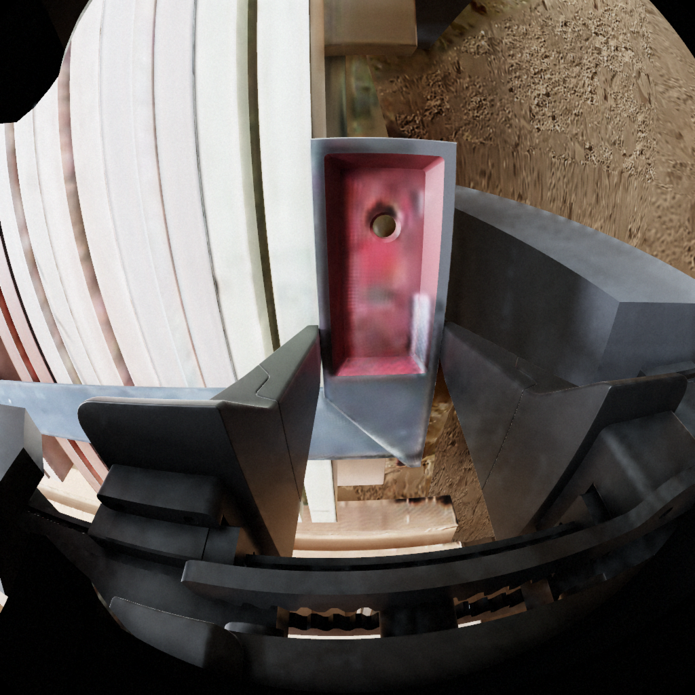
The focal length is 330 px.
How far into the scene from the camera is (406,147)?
78mm

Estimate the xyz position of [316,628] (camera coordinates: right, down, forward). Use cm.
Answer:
(-0.5, 4.9, 4.3)

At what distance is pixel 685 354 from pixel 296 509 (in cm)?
23.0

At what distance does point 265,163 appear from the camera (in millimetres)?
84

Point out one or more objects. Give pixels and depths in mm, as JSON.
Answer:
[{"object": "slat", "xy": [172, 231], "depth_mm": 93}, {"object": "try square", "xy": [374, 393], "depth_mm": 119}]

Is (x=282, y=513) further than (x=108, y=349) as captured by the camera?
No

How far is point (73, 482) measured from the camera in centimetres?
35.3

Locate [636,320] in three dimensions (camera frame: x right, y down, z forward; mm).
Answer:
(138, -13, 115)

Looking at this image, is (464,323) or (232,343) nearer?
(232,343)

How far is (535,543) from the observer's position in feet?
0.145

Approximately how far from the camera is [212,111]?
0.244 feet

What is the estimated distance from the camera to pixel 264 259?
11.3 cm

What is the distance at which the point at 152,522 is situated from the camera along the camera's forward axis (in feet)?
0.140

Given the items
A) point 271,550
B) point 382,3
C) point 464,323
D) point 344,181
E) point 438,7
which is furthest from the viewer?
point 438,7

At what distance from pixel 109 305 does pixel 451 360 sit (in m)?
0.128

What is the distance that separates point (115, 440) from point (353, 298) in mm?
81

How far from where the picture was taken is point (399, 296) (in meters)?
0.105

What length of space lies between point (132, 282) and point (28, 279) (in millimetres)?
65
